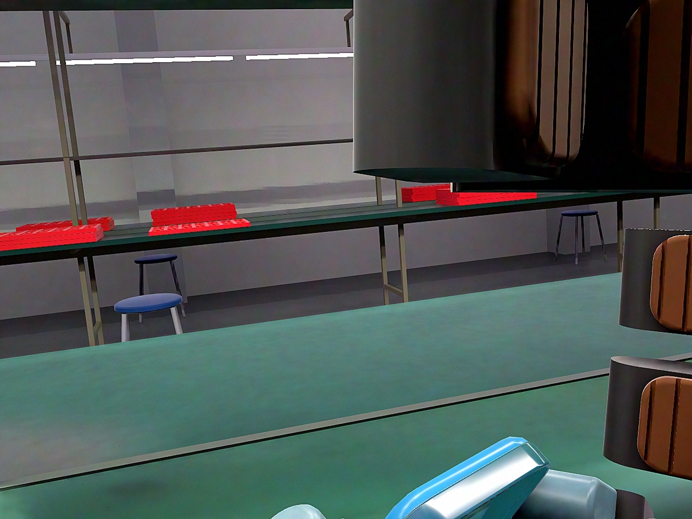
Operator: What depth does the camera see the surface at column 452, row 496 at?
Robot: 108 millimeters.
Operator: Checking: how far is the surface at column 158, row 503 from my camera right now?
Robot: 545 millimeters.
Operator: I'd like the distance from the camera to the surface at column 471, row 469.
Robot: 113 millimeters.
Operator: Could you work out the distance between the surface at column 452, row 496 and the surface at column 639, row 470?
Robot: 512 millimeters.
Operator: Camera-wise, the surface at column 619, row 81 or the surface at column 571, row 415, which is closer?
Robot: The surface at column 619, row 81.
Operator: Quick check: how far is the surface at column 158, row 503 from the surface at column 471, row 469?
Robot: 504 millimeters.
